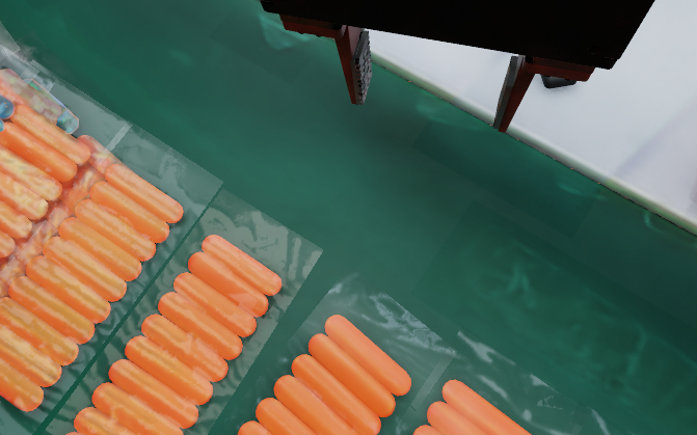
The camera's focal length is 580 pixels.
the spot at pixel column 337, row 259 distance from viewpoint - 15 inches
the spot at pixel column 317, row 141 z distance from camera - 16 inches
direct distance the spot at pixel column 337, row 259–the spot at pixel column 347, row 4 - 7 inches
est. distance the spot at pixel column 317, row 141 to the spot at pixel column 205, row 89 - 4 inches
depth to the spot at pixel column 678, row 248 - 14 inches
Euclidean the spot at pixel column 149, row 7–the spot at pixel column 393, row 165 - 9 inches
